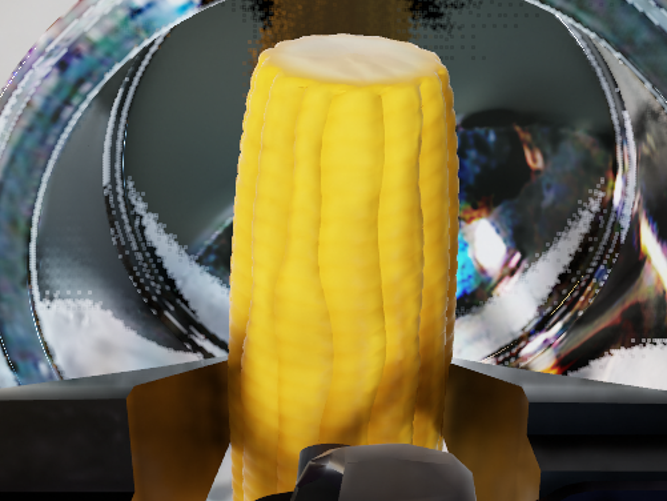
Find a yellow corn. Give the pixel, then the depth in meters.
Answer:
(366,323), 0.156 meters

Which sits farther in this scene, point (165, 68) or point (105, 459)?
point (165, 68)

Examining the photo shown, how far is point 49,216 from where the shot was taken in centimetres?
24.6

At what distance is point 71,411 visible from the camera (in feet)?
0.440

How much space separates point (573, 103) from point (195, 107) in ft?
0.466

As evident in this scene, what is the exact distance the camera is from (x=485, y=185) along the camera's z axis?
1.050 ft

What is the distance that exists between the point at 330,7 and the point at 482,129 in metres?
0.075

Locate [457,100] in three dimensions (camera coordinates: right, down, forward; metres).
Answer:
(0.047, -0.057, 0.302)

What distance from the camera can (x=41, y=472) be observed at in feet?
0.452

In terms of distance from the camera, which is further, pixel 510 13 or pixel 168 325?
pixel 168 325

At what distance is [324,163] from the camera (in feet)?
0.475

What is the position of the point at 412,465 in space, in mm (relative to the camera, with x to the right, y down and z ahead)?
(7, 19, 70)

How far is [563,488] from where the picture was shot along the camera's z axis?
122mm

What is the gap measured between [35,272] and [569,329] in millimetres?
208

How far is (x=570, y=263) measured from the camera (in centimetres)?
33.1

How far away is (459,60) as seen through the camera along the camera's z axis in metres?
0.292

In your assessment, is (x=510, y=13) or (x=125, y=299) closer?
(x=510, y=13)

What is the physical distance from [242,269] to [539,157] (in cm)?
18.0
